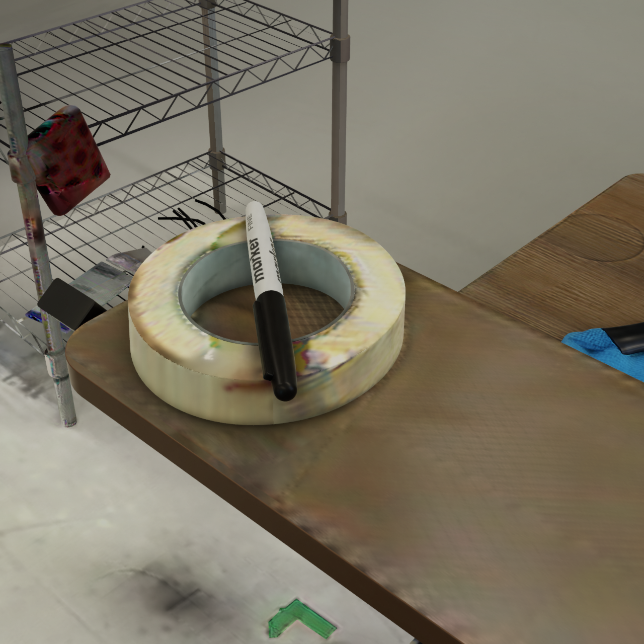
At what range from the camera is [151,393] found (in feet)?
1.398

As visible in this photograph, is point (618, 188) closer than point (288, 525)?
No

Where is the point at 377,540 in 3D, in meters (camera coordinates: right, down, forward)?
(0.019, 0.075, 0.365)

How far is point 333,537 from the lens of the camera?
1.201ft

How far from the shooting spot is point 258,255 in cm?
44.4

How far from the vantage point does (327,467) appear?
15.47 inches

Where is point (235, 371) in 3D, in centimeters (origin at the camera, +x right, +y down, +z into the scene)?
(-3.3, 1.9, 40.1)

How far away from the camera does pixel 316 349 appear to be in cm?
41.2

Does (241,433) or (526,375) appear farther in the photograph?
(526,375)

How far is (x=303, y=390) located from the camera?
0.404m

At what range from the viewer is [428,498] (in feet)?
1.247

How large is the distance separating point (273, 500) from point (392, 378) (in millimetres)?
81

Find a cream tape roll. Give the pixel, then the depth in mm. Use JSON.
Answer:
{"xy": [185, 355], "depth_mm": 409}

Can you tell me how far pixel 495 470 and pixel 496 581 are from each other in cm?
5.2

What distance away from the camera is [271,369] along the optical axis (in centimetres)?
38.6

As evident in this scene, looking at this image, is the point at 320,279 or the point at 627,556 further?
the point at 320,279

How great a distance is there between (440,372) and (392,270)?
0.163ft

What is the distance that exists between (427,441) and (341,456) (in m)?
0.034
